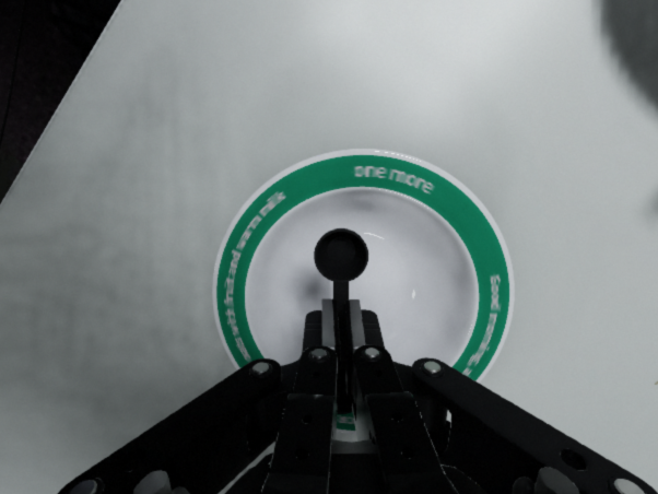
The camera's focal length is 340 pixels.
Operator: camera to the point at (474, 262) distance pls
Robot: about 18.0cm
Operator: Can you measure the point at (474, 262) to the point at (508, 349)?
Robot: about 10.0cm
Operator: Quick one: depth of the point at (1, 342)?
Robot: about 26.0cm
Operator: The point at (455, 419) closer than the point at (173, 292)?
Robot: yep
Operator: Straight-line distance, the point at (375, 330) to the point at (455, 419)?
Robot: about 4.6cm
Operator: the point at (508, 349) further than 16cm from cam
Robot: yep
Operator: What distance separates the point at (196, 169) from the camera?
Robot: about 22.4cm
